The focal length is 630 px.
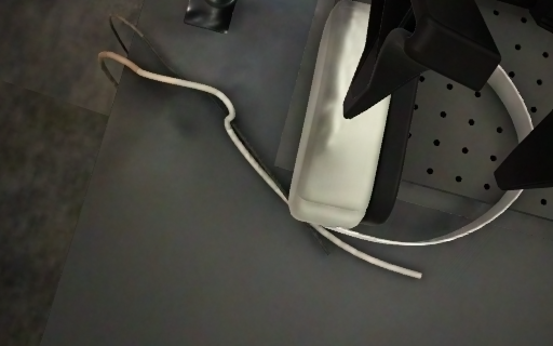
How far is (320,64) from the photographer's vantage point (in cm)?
50.1

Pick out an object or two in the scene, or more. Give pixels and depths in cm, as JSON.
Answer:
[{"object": "headset", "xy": [354, 160], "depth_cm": 45.0}]

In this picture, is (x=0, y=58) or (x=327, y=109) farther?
(x=0, y=58)

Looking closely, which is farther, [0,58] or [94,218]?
[0,58]

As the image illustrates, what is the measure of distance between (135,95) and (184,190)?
0.302 feet

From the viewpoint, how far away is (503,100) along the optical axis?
0.54 m

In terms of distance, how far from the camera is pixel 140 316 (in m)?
0.52

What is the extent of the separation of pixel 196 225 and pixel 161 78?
0.13 metres

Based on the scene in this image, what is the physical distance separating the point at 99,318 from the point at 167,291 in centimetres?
5.9

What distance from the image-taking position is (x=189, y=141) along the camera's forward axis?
0.54 meters

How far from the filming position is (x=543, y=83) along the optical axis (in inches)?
21.58

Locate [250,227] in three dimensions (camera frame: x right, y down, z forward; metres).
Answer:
(-0.022, 0.046, 0.533)

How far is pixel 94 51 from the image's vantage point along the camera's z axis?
154.8cm

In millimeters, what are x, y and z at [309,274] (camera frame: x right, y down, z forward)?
(28, 86, 531)

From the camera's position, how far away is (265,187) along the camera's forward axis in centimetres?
53.7

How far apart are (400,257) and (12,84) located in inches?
50.29

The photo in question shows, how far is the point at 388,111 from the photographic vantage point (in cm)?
46.1

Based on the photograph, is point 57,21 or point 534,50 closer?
point 534,50
